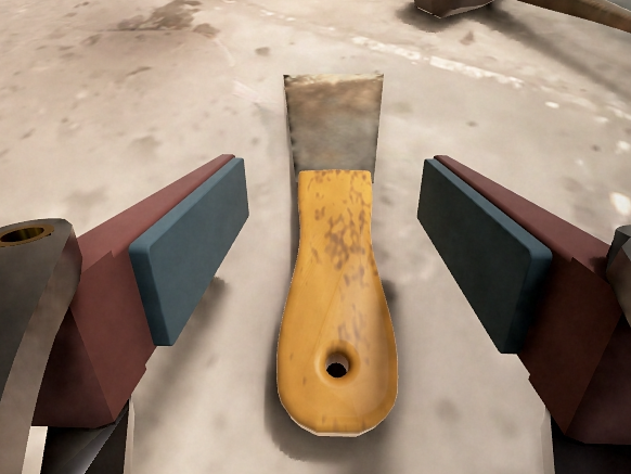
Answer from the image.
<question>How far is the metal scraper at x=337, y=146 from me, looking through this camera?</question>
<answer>16.0 cm</answer>
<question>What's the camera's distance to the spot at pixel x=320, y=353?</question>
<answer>9.8 cm</answer>
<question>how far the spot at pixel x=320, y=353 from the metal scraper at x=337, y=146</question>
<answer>10.0 cm</answer>
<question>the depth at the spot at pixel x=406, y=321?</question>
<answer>12.0 cm</answer>
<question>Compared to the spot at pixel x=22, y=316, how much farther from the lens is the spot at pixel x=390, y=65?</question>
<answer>17.8 cm</answer>
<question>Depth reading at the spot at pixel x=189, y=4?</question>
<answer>25.5 cm</answer>
